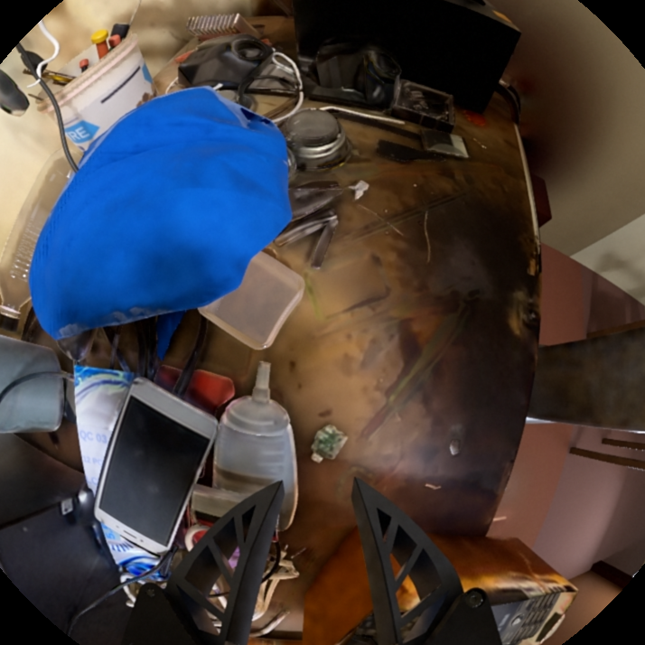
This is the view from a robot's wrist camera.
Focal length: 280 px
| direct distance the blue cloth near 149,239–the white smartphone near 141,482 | 17.6 cm. |
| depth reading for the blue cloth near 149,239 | 10.6 cm. |
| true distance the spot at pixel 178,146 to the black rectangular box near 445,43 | 30.6 cm. |
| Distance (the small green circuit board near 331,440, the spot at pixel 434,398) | 8.4 cm. |
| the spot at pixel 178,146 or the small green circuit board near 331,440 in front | The spot at pixel 178,146. |
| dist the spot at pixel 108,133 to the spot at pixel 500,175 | 37.9 cm. |
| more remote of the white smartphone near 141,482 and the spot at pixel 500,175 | The spot at pixel 500,175. |
